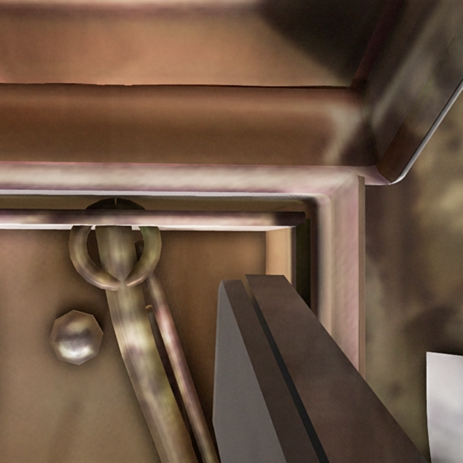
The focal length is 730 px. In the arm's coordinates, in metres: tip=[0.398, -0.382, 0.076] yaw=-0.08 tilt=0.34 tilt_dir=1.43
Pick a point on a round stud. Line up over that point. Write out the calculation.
Round stud: at (71, 333)
Spot straight below the gripper: (104, 317)
Gap right in the picture ≈ -0.005 m
Gap up in the picture ≈ -0.001 m
Picture right, in the arm's axes = (cos(yaw), sin(yaw)) = (cos(-0.08), sin(-0.08)) = (0.997, -0.080)
Picture up, in the arm's axes = (-sin(yaw), cos(yaw)) = (0.080, 0.997)
Move = gap right · picture right + gap up · picture up = -0.005 · (0.997, -0.080) + (-0.001) · (0.080, 0.997) = (-0.005, -0.001) m
New position = tip + move = (0.398, -0.382) + (-0.005, -0.001) = (0.393, -0.383) m
Distance to move = √((-0.005)² + (-0.001)²) = 0.005 m
Lined up to begin with (within 0.02 m)? 0.005 < 0.02, so yes
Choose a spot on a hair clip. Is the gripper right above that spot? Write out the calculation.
Hair clip: at (148, 349)
Spot straight below the gripper: (104, 317)
Gap right in the picture ≈ 0.005 m
Gap up in the picture ≈ -0.003 m
Picture right, in the arm's axes = (cos(yaw), sin(yaw)) = (cos(-0.08), sin(-0.08)) = (0.997, -0.080)
Picture up, in the arm's axes = (-sin(yaw), cos(yaw)) = (0.080, 0.997)
Move = gap right · picture right + gap up · picture up = 0.005 · (0.997, -0.080) + (-0.003) · (0.080, 0.997) = (0.005, -0.003) m
New position = tip + move = (0.398, -0.382) + (0.005, -0.003) = (0.403, -0.385) m
Distance to move = √(0.005² + (-0.003)²) = 0.006 m
Lined up (within 0.02 m)? 0.006 < 0.02, so yes
